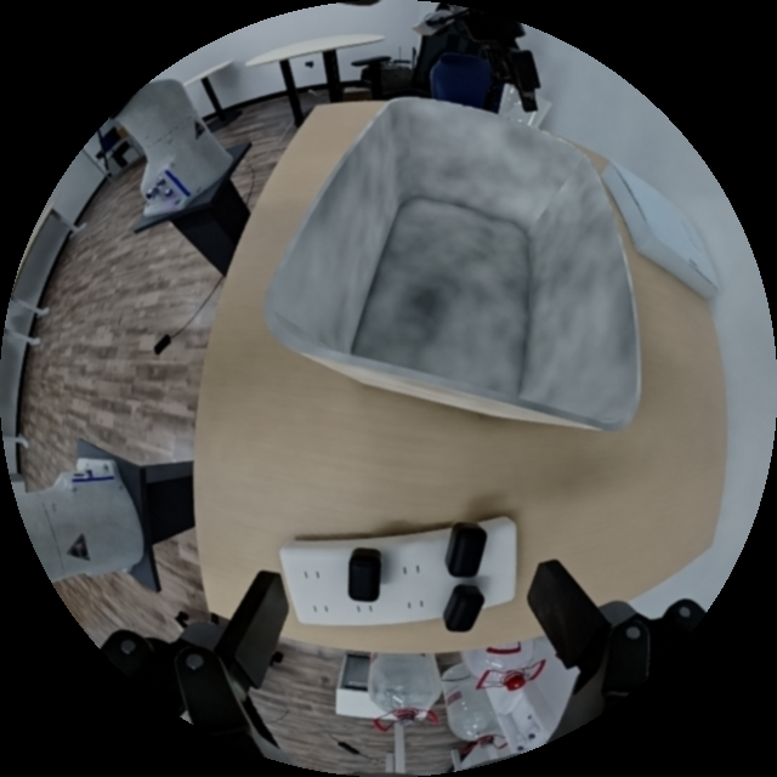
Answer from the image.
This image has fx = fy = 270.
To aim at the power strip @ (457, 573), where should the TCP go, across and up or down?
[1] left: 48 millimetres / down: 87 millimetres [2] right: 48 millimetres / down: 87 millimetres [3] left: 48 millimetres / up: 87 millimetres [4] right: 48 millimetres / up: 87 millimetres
2
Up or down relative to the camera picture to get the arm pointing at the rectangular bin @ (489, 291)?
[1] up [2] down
1
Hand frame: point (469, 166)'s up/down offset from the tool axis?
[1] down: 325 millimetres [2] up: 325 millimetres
2
